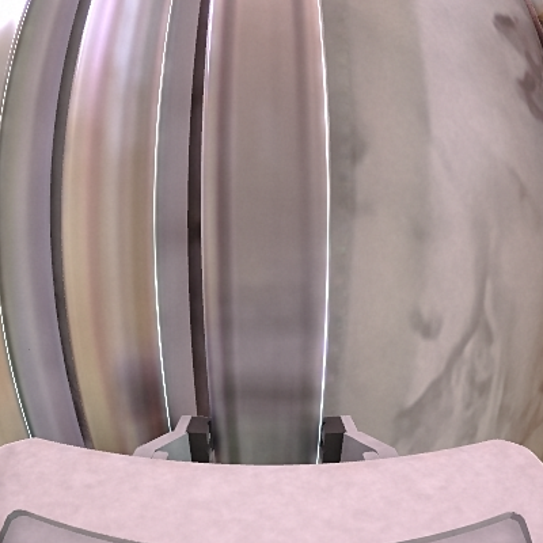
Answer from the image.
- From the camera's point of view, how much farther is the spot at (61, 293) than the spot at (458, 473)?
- About 100 mm
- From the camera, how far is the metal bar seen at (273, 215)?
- About 123 mm
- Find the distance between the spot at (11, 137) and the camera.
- About 127 mm
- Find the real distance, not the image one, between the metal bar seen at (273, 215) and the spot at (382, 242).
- About 80 mm
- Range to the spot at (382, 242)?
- About 176 mm
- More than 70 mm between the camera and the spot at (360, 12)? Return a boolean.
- True
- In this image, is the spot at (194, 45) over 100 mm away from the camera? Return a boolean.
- True
